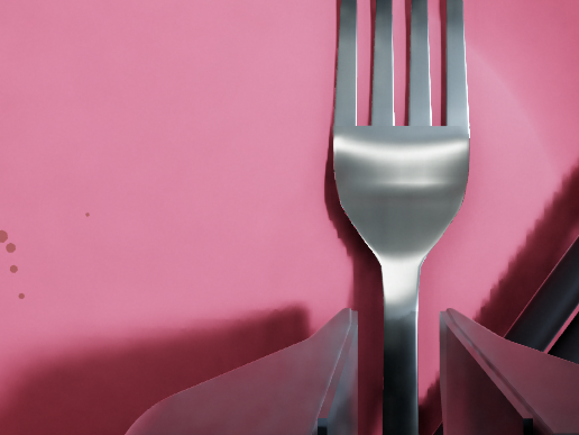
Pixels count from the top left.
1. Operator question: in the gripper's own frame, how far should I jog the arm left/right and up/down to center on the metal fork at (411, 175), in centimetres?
0.3 to the right, then 2.8 up
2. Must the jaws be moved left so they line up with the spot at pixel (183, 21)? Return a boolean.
True
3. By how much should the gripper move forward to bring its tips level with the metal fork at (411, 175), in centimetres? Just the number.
1.6
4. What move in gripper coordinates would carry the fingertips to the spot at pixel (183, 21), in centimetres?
4.0 to the left, then 5.7 up, then 2.0 forward
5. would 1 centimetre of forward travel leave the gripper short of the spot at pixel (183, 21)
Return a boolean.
True
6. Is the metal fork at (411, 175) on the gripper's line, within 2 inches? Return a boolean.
True
